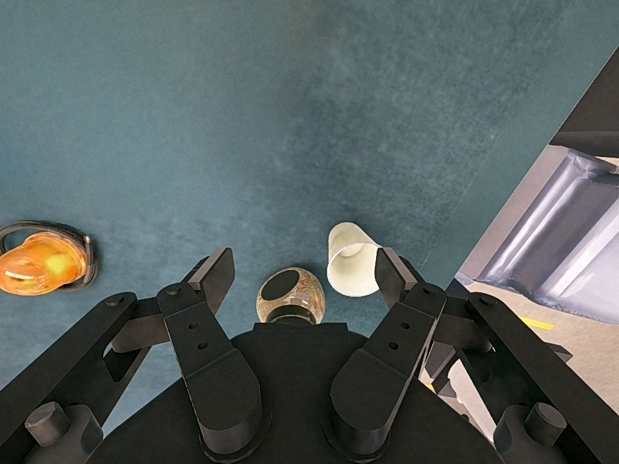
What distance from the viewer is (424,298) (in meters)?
0.084

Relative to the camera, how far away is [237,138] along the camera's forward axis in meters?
0.269

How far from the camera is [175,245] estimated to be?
0.322 meters

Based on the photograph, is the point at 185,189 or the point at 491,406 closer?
the point at 491,406

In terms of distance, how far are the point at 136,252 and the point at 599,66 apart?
62.6 centimetres

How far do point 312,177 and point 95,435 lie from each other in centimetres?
27.2

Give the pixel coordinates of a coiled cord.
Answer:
(92, 270)

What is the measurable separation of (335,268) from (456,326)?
213 millimetres

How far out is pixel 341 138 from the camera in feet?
0.900

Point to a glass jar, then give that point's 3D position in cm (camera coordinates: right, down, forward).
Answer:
(289, 280), at (-2.7, 6.6, 30.2)

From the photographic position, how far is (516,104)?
268mm

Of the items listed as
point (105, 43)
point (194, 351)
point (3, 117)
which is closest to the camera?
point (194, 351)

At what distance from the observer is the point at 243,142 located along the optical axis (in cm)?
27.1

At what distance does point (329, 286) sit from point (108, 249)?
1.078ft

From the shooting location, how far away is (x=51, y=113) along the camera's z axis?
251 millimetres

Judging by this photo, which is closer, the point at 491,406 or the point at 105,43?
the point at 491,406

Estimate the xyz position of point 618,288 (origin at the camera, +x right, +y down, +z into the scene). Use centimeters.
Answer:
(48.6, 8.9, 35.2)

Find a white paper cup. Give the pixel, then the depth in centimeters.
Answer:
[356,246], 32.9 centimeters

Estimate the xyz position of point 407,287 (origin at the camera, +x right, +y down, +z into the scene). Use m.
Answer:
(0.042, 0.024, 0.096)

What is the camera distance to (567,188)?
0.360 m
